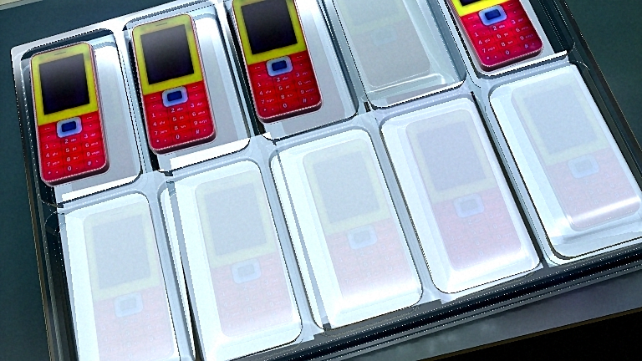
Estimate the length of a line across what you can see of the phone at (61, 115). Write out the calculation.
Actual span ≈ 5.6 cm
Opposite edges: (34, 119), (103, 109)
Span in pixels = √((103 − 34)² + (119 − 109)²) = 70 px
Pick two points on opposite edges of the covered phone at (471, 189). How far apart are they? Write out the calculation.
Actual span ≈ 7.3 cm
Opposite edges: (410, 211), (504, 178)
Span in pixels = √((504 − 410)² + (211 − 178)²) = 100 px
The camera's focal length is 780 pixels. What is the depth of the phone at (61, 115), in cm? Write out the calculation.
Distance = focal length × actual span ÷ span in pixels = 780 × 5.6 ÷ 70 = 62.4 cm
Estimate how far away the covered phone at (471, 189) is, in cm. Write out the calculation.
Distance = focal length × actual span ÷ span in pixels = 780 × 7.3 ÷ 100 = 56.9 cm
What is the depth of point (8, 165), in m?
0.652
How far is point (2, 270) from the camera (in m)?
0.614
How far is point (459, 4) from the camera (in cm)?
63.5
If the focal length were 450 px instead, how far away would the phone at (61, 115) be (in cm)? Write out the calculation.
Distance = focal length × actual span ÷ span in pixels = 450 × 5.6 ÷ 70 = 36.0 cm
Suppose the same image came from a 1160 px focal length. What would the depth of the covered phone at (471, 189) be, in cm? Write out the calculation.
Distance = focal length × actual span ÷ span in pixels = 1160 × 7.3 ÷ 100 = 84.7 cm
